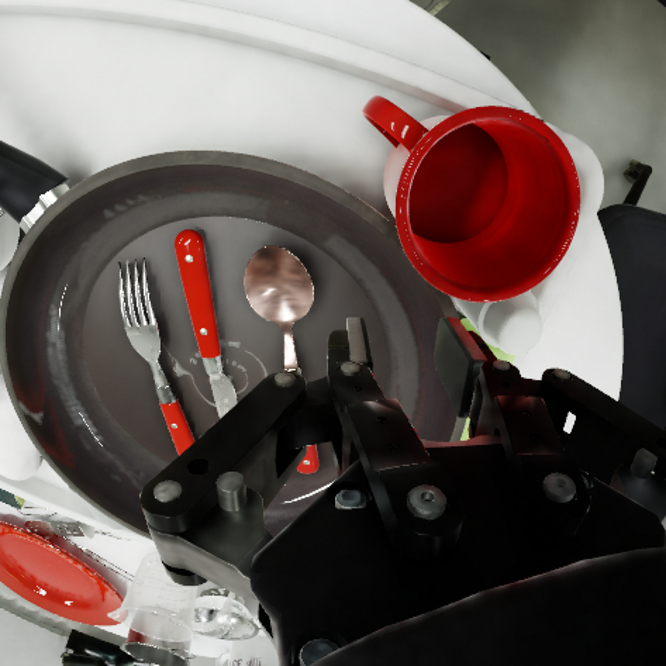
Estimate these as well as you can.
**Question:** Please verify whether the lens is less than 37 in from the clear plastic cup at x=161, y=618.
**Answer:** yes

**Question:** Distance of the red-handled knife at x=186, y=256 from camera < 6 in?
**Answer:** no

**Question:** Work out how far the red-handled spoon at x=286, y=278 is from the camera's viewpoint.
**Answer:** Its depth is about 10.3 in.

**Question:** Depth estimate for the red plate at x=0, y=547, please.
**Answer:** I'd say 17.9 in.

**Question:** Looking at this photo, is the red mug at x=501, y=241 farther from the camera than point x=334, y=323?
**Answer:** no

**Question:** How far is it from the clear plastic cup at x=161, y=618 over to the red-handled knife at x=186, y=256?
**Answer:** Looks like 16.4 in.

